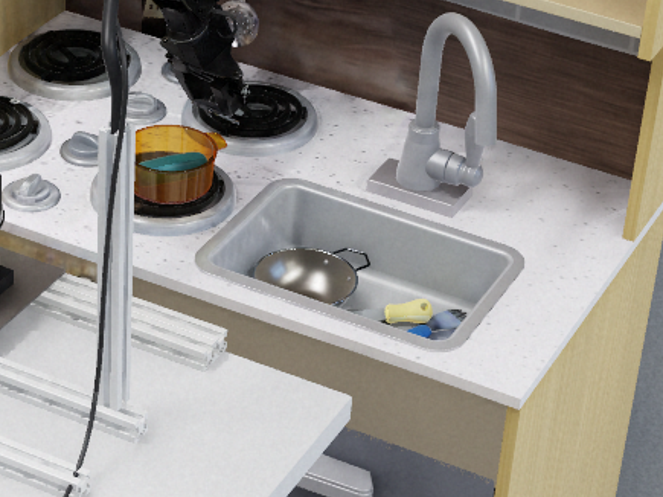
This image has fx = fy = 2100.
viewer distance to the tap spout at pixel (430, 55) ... 1.90 m
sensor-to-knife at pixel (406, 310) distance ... 1.92 m
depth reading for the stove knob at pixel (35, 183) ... 1.93 m
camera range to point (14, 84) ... 2.12 m
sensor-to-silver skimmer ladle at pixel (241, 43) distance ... 2.10 m
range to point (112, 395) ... 1.65 m
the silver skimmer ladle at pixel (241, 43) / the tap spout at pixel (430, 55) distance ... 0.26 m
